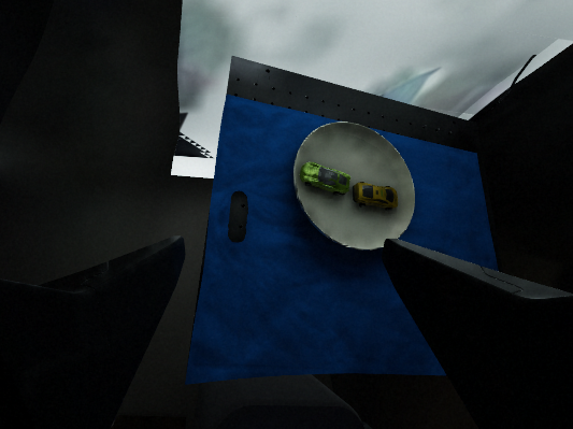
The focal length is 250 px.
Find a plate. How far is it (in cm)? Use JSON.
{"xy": [369, 163], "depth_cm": 41.1}
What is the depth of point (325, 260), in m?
0.353
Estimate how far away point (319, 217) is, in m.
0.364
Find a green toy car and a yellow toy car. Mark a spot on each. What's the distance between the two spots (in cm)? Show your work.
Green toy car: at (328, 179), depth ~ 35.9 cm
Yellow toy car: at (390, 199), depth ~ 38.1 cm
Gap in the image plane ~ 10.4 cm
Depth gap = 38.1 - 35.9 = 2.2 cm
Total distance = sqrt(gap in the image plane**2 + depth gap**2) = sqrt(10.4**2 + 2.2**2) = 10.6 cm
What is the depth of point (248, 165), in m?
0.362
